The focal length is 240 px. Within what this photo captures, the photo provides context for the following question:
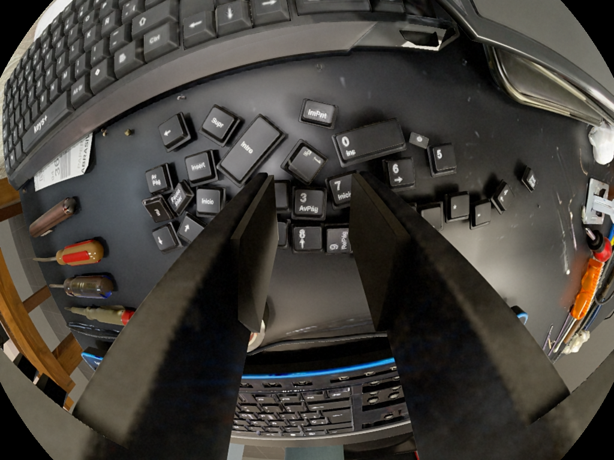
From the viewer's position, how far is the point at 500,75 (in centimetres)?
8.2

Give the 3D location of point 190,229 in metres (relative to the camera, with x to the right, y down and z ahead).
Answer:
(-0.066, 0.000, 0.123)

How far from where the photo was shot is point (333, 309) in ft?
0.487

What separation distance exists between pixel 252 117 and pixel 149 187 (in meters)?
0.072

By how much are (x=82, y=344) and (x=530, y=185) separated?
49.4 centimetres

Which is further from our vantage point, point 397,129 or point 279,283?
point 279,283

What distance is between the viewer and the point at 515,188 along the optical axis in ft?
0.396

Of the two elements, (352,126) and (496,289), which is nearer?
(352,126)

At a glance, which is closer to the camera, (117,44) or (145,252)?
(117,44)

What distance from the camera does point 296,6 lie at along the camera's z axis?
0.081 metres

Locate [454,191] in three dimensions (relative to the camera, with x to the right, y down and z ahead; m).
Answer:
(0.090, -0.024, 0.123)

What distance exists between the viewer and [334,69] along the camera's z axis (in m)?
0.104

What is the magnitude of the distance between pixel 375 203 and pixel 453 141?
0.327ft

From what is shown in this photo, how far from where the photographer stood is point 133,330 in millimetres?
21

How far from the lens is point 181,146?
0.117 m

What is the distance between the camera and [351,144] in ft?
0.354

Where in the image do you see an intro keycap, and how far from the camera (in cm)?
(249,160), 11.1 cm

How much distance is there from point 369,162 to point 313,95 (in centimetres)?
4.6

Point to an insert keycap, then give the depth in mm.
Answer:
(204, 172), 113 mm
